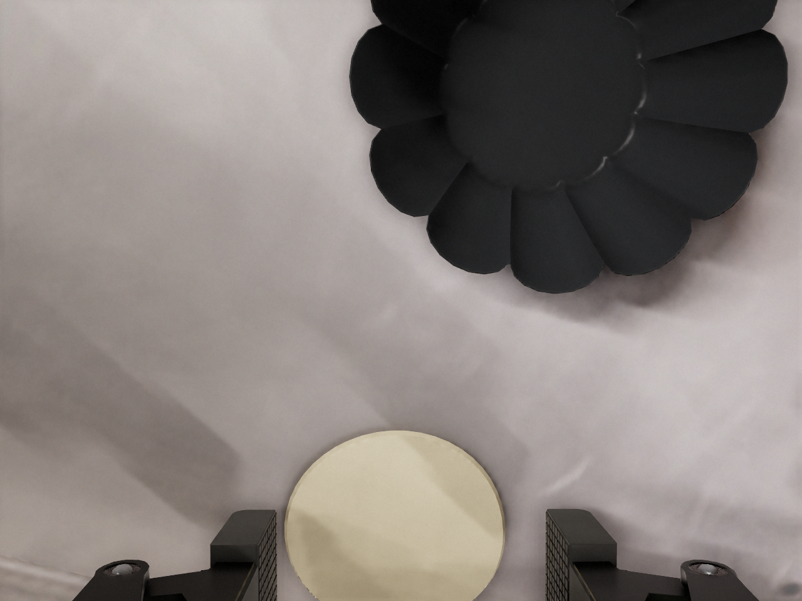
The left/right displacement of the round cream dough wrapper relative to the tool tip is 0.014 m to the left.
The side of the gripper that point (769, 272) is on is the right.
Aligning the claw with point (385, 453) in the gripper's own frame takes 0.005 m to the left and 0.018 m up.
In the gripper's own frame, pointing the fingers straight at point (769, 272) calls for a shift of 0.067 m to the right and 0.053 m up.
